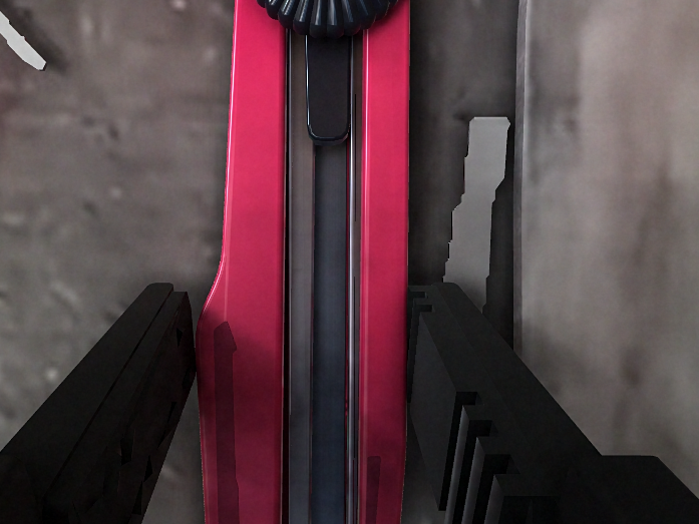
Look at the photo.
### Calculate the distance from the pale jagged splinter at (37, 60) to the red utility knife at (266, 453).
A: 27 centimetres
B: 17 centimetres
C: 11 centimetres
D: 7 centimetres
D

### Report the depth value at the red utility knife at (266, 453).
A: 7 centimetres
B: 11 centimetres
A

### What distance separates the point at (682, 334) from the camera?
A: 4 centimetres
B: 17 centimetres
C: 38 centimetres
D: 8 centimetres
D

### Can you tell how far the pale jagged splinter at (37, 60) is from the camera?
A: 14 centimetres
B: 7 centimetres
B

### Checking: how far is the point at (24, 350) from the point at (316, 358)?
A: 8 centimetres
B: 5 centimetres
B

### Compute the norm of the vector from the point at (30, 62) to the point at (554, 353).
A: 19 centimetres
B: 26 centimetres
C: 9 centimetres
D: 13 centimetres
C

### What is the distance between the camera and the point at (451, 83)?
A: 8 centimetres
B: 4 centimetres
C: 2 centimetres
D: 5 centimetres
A

